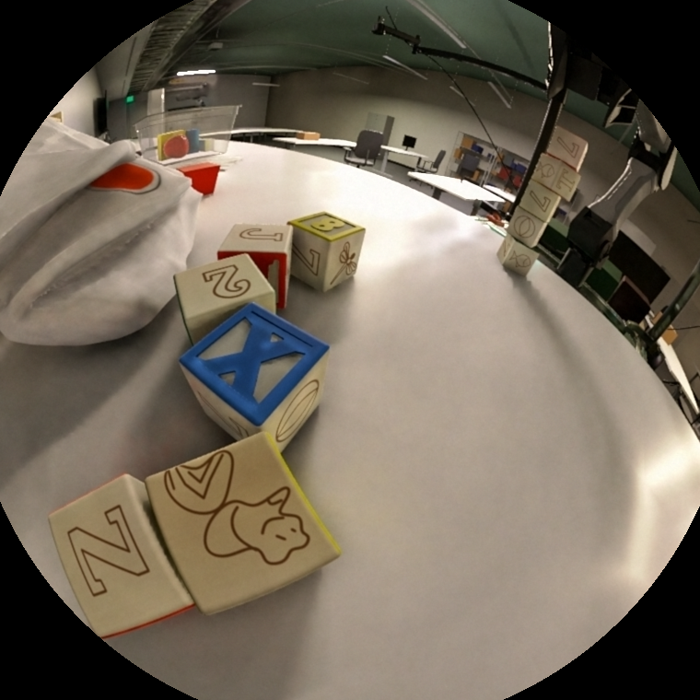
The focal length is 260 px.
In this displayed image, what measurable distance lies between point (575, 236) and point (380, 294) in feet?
1.462

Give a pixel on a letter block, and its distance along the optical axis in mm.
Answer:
[540,203], 164 mm

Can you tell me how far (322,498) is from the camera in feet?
0.231

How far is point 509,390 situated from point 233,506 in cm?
12.5

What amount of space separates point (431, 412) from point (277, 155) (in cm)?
56.6

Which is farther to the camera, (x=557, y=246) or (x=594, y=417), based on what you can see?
(x=557, y=246)

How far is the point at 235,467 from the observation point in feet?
0.146

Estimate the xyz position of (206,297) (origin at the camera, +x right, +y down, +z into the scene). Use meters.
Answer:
(-0.045, -0.016, 0.073)

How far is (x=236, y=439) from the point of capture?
7.7 cm

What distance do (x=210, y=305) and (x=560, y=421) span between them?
0.166 metres

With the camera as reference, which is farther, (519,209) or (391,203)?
(391,203)

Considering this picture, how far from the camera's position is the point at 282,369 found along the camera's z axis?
0.206 ft

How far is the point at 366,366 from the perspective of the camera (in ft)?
0.353

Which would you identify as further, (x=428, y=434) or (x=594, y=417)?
(x=594, y=417)

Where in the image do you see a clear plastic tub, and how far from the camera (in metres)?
[209, 125], 0.334 metres

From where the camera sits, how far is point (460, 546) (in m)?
0.064

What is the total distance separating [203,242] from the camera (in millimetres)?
151

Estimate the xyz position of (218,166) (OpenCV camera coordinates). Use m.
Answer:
(-0.137, -0.191, 0.204)

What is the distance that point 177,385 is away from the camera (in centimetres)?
8.4
